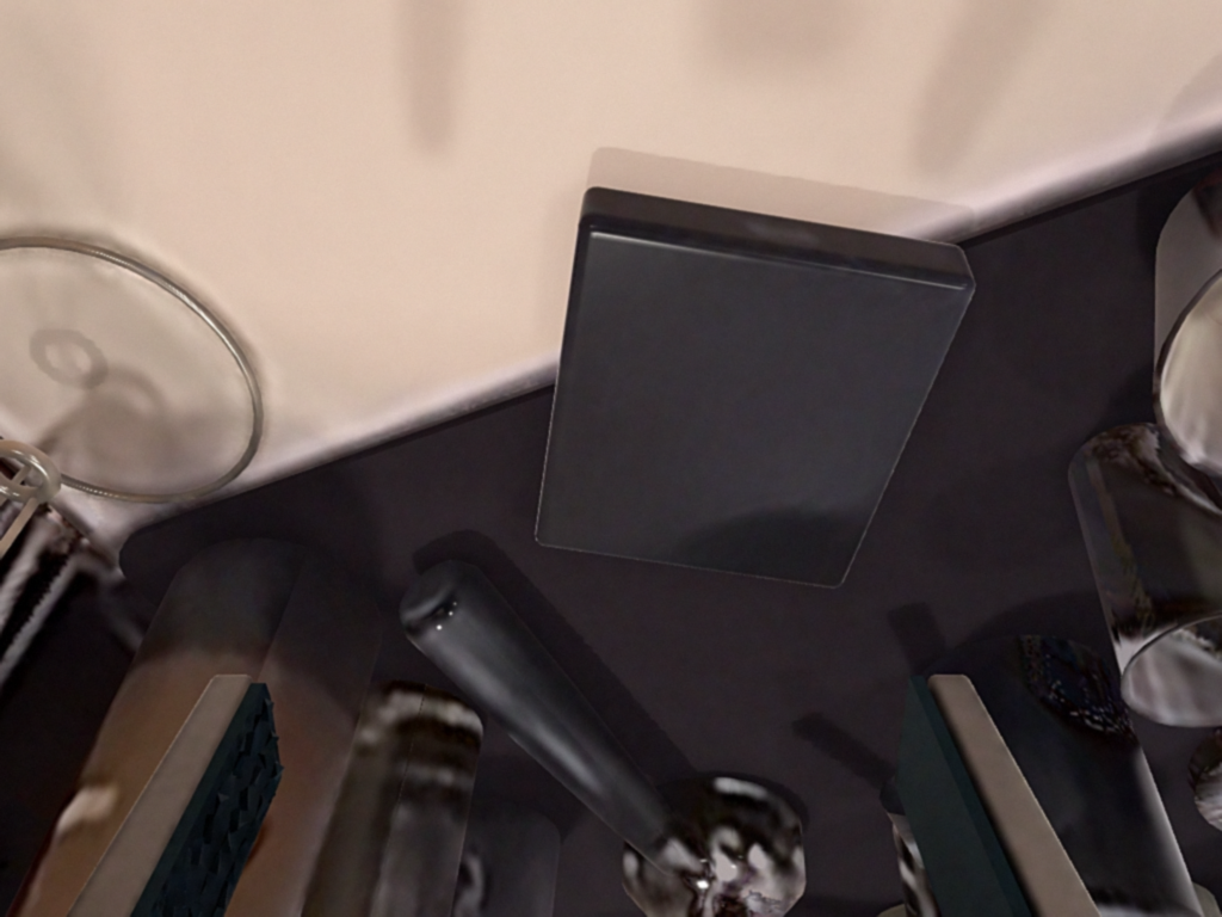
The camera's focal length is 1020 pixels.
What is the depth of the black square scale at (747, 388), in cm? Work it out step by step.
Real size ≈ 8.6 cm
Opposite edges: (558, 364), (917, 416)
Apparent size = sqrt((917 - 558)^2 + (416 - 364)^2) = 363 px
Depth = focal length * real size / apparent size = 1020 * 8.6 / 363 = 24.2 cm
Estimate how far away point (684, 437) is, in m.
0.251
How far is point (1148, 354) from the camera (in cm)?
24.8
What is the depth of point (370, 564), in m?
0.316
